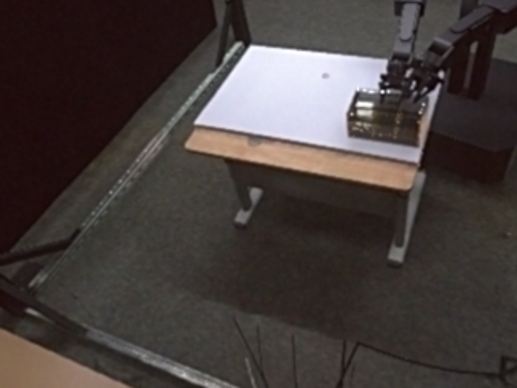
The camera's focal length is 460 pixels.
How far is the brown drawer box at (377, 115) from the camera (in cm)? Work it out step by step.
Physical span: about 24.4 cm
Opposite edges: (347, 111), (426, 122)
Span in pixels = sqrt((426 - 347)^2 + (122 - 111)^2) = 80 px
Distance from the camera = focal length * physical span / span in pixels = 460 * 24.4 / 80 = 140.3 cm
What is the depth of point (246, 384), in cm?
163.2
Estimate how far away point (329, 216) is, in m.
2.052
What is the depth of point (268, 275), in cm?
190.1
